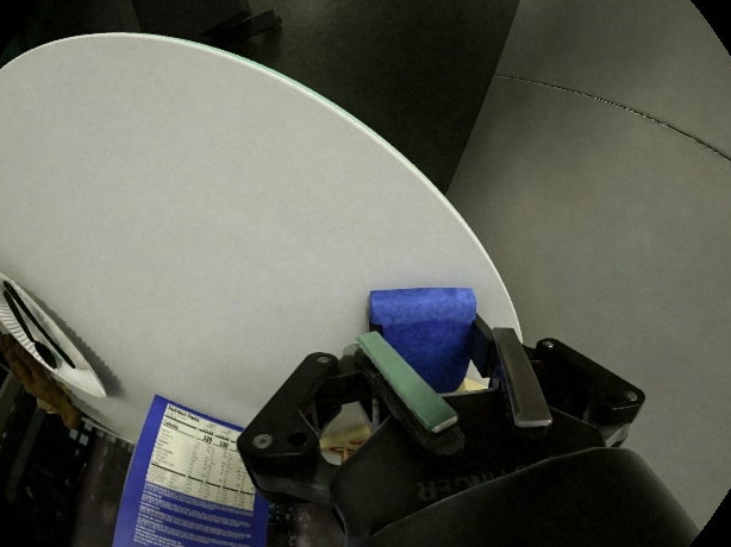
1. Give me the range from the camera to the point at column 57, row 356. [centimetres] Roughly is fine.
About 23 cm.
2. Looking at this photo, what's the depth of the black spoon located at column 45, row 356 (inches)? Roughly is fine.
I'd say 9 in.
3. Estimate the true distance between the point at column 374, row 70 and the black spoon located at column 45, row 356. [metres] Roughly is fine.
I get 1.22 m.
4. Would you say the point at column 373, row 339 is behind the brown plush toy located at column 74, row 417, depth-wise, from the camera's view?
No.
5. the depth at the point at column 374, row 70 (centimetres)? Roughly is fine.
Around 91 cm.
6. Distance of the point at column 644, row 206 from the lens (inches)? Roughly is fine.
About 13 in from the camera.
